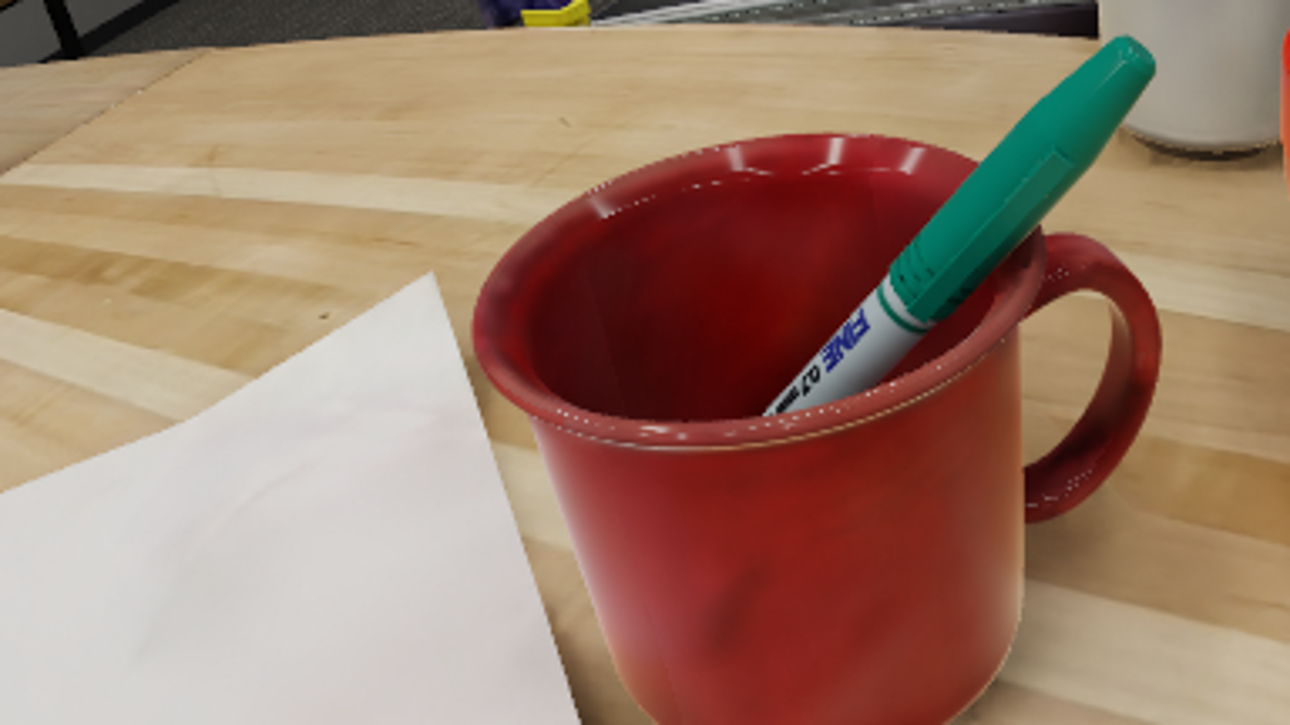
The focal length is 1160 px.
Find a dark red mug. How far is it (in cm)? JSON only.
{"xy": [824, 589], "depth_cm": 16.2}
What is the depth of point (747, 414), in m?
0.238
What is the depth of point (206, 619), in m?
0.260
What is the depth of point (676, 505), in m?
0.157
